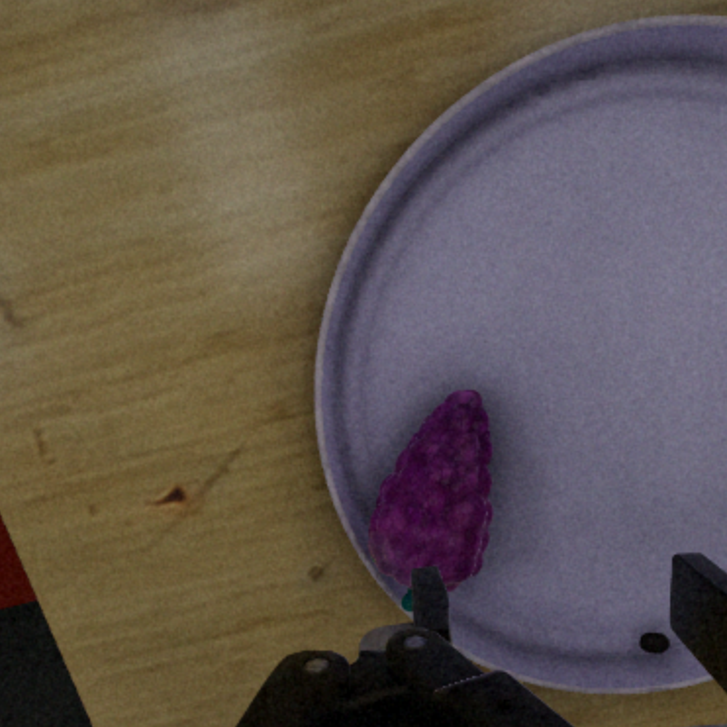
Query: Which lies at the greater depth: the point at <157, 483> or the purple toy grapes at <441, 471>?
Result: The point at <157, 483>.
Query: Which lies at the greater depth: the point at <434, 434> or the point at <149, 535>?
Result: The point at <149, 535>.
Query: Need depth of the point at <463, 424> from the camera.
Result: 22 centimeters.
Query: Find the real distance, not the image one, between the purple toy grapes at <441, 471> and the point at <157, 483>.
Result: 12 centimeters.
